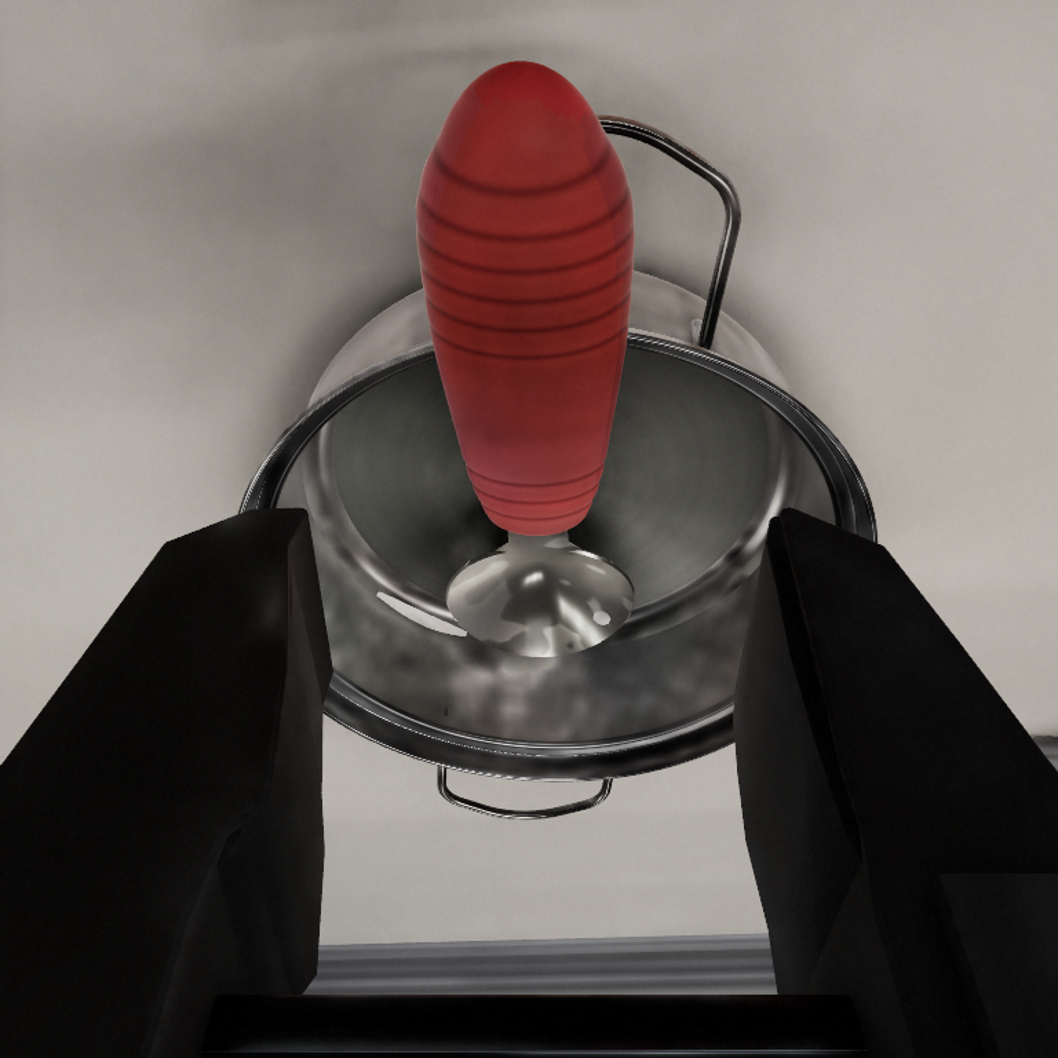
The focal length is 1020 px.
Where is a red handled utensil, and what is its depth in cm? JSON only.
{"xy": [524, 139], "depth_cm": 8.7}
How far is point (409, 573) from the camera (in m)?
0.199
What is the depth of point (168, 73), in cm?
13.6
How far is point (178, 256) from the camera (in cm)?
15.4
